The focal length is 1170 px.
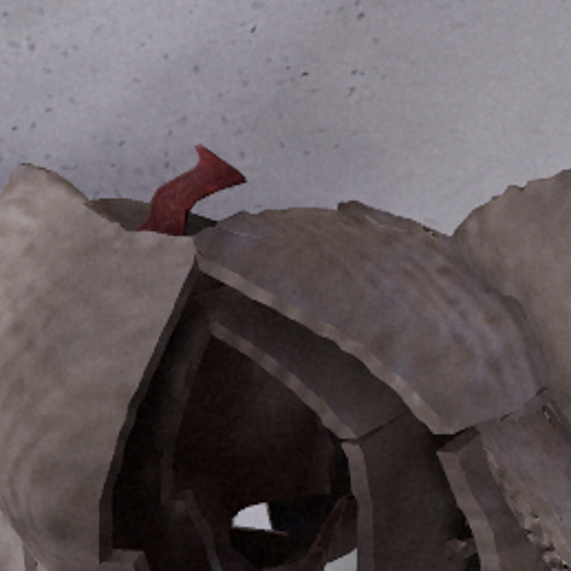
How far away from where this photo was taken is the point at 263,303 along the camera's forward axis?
0.450ft

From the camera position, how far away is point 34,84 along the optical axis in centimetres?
39.7

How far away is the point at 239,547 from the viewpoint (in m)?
0.198

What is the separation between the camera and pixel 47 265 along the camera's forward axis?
0.144 m

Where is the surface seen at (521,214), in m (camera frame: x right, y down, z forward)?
(0.030, -0.009, 0.149)

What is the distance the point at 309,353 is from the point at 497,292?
0.028m

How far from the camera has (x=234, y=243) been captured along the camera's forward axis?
0.455ft

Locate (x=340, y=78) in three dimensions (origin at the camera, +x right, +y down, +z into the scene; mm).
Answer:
(21, -77, 435)

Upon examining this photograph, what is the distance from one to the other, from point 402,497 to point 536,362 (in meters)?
0.025

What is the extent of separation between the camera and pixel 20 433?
134 mm

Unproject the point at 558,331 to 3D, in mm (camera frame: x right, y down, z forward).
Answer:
(35, 6, 151)

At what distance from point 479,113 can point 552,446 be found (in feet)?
1.086

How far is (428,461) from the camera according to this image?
153 millimetres

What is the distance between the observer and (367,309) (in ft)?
0.462

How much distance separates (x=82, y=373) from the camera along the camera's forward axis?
0.433 ft
